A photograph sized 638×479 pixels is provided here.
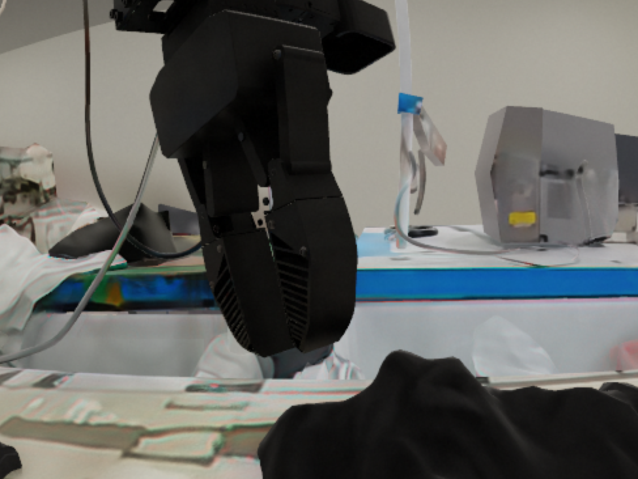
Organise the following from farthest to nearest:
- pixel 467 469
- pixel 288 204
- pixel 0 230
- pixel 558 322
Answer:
pixel 0 230 > pixel 558 322 > pixel 288 204 > pixel 467 469

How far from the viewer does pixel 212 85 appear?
8.33 inches

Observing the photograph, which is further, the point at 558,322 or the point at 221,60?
the point at 558,322

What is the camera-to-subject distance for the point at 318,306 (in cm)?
20.4

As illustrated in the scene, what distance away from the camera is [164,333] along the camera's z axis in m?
0.68

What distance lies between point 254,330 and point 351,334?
1.413 ft

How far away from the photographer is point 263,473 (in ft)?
0.68

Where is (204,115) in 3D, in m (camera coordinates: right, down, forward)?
(-0.051, -0.055, 0.218)

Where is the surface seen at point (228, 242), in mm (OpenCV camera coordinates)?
(-44, 1, 244)

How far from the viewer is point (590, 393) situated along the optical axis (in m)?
0.18

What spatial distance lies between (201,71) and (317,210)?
8.3cm

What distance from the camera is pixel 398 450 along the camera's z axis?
0.547 feet

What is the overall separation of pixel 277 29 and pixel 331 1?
8.9 centimetres

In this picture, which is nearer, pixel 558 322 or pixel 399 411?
pixel 399 411

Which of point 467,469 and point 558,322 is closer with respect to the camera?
point 467,469

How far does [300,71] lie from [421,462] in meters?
0.16

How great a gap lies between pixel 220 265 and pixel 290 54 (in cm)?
10.6

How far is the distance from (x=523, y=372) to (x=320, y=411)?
0.31 meters

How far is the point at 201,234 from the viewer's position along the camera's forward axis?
256 millimetres

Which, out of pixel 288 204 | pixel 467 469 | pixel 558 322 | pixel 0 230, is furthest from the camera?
pixel 0 230

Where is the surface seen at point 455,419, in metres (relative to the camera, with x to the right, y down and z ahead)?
(0.052, 0.068, 0.182)

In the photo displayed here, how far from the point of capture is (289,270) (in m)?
0.21

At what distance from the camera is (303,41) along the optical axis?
0.743 ft
